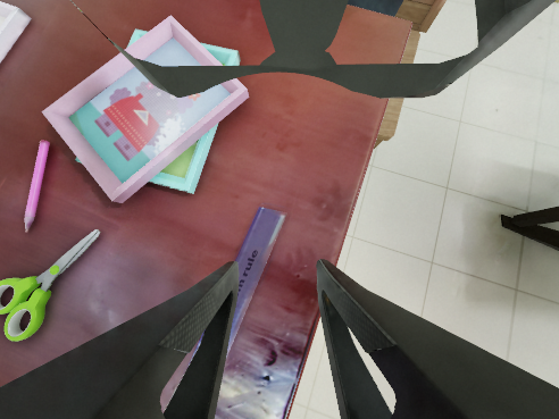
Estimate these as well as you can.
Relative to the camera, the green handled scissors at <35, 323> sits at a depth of 18.7 centimetres.
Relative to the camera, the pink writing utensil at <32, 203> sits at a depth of 20.6 centimetres.
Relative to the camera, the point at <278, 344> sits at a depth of 18.9 centimetres.
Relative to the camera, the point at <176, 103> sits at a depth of 20.9 centimetres.
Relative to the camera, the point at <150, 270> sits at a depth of 20.1 centimetres.
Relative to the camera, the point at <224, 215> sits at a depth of 20.8 centimetres.
